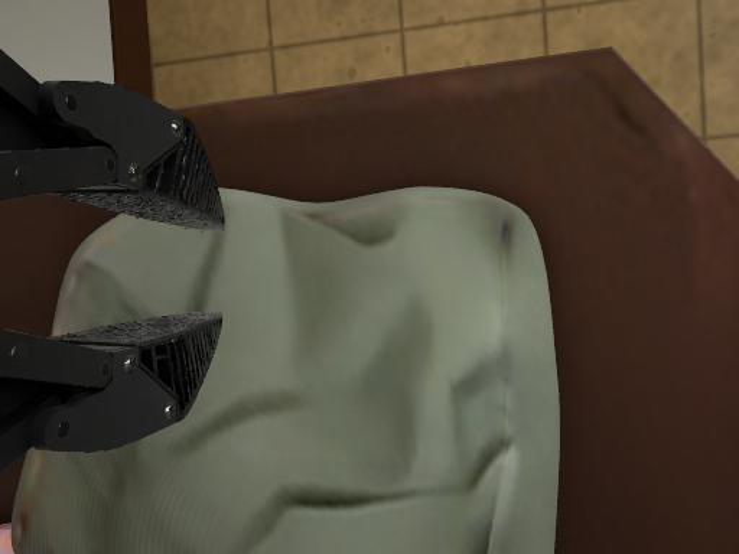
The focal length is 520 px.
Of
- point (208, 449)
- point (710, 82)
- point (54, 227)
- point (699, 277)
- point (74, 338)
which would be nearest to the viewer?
point (74, 338)

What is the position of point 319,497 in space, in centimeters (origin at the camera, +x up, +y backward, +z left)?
(-9.4, -22.3, 2.1)

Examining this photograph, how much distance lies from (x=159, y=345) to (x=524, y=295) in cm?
16.6

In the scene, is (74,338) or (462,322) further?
(462,322)

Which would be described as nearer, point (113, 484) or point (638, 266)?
point (113, 484)

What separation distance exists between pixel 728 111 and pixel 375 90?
1029 mm

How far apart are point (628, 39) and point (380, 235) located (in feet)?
3.375

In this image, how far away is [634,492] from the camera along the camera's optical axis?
270 millimetres

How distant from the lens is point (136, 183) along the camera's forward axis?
0.419ft

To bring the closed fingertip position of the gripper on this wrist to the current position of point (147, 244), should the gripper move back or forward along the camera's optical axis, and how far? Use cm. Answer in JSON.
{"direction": "forward", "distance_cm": 5.4}

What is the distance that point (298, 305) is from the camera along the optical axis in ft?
0.798

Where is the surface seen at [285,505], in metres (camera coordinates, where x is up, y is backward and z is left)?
(-0.098, -0.224, 0.036)

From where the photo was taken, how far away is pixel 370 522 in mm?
222

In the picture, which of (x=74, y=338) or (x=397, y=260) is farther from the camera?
(x=397, y=260)

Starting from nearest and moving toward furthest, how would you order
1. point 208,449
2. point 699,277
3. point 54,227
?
point 208,449, point 699,277, point 54,227

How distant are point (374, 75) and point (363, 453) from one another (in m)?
1.015

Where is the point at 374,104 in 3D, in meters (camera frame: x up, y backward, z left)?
(0.092, -0.278, -0.003)

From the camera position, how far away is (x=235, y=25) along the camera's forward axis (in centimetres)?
114.6

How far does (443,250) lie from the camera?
0.815 ft

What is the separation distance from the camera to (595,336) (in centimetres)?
26.8

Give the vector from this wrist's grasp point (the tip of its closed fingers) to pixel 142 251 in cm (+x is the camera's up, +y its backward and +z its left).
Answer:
(1.0, -5.3, 5.0)

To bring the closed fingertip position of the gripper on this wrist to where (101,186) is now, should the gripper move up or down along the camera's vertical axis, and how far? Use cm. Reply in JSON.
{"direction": "up", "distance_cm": 2.0}

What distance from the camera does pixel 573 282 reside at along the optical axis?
10.56 inches

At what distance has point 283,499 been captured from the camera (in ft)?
0.735

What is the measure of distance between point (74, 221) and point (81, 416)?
237 mm

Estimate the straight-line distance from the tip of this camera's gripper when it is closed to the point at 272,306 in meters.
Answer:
0.048

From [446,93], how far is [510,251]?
0.300 ft
